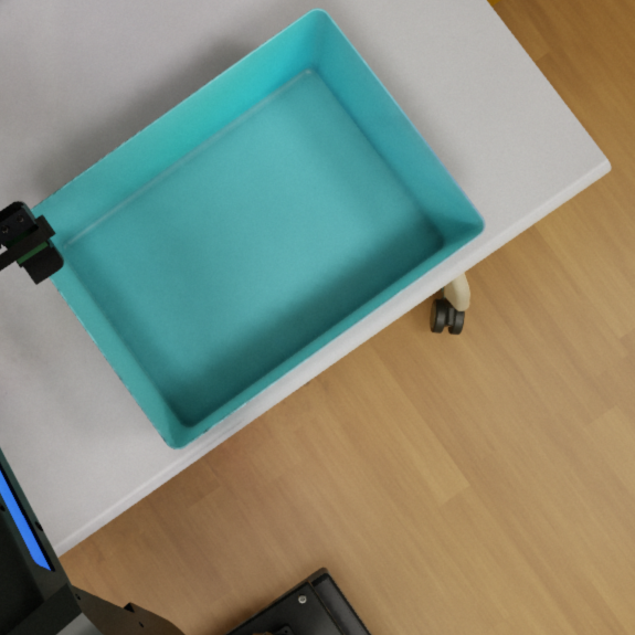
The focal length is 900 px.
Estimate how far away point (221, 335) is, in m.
0.881
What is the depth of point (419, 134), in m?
0.783
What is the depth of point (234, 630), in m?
0.755
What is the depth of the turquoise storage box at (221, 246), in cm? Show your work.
Physical size ≈ 34.6 cm
Edges: (91, 339), (406, 115)
Size in pixels = √((406 − 91)² + (339 − 115)²) = 387 px
Depth = focal length × physical size ÷ size in pixels = 900 × 34.6 ÷ 387 = 80.5 cm
